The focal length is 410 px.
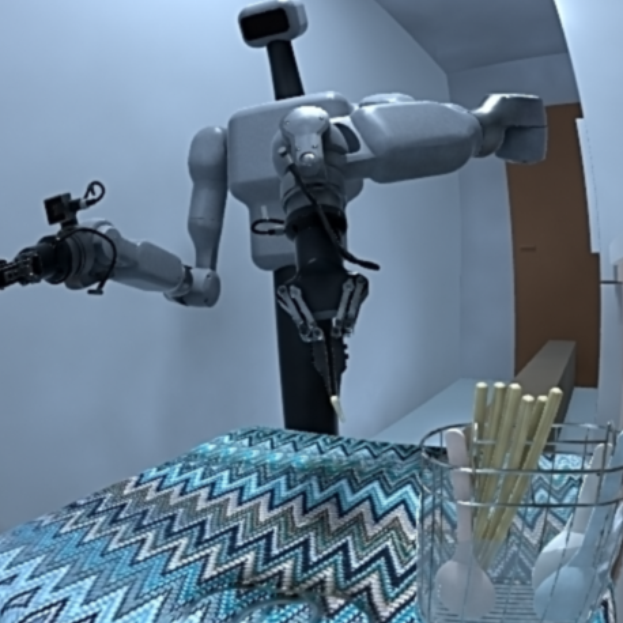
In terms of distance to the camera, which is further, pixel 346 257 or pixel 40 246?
pixel 40 246

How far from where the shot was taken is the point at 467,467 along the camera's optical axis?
8.26 inches

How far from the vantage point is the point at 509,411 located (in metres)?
0.18

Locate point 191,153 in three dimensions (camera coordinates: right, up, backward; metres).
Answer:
(-0.292, 0.382, -0.912)

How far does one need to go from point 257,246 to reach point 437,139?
1.597ft

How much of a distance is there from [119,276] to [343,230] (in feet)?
1.52

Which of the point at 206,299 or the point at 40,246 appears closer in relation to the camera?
the point at 40,246

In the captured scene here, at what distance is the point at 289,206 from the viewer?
44.1cm

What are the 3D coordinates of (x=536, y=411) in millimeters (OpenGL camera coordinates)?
(116, -51, -184)

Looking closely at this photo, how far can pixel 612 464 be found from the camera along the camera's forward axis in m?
0.18

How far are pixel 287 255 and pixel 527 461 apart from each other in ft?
2.33

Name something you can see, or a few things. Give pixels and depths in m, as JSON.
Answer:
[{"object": "utensil holder", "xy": [459, 580], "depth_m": 0.205}, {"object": "wooden chopstick", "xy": [514, 459], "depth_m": 0.190}]

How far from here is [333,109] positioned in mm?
782

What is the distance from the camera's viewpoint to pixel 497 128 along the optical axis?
0.51m

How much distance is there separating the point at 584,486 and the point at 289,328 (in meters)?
0.70

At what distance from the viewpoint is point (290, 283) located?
0.41 meters

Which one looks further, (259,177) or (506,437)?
(259,177)

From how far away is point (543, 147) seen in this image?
539 mm
